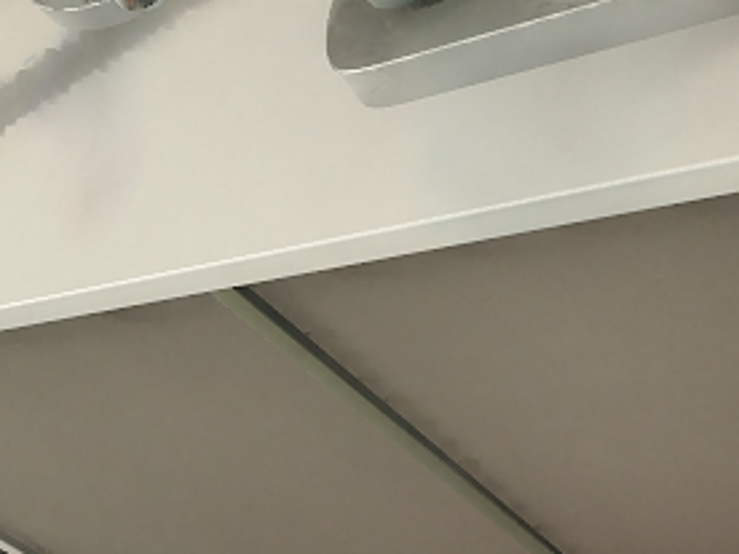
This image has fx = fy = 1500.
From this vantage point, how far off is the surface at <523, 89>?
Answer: 37.2 centimetres
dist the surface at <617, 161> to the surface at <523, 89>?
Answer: 4.0 centimetres
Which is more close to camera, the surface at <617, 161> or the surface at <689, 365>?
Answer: The surface at <617, 161>
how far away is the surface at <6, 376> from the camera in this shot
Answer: 50.8 centimetres
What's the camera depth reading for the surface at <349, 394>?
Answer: 46.0 centimetres
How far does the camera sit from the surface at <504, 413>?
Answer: 45.8 centimetres
